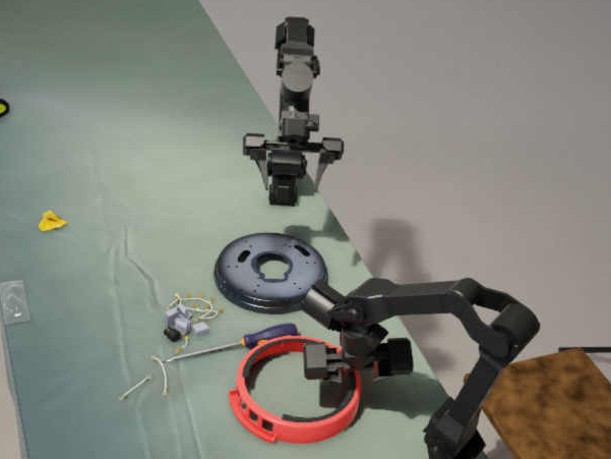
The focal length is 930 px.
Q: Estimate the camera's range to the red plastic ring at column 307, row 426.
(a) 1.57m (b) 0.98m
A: a
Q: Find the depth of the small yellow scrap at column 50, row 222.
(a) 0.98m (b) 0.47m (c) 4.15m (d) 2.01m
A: d
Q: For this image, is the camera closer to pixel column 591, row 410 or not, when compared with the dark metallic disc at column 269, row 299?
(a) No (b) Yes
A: a
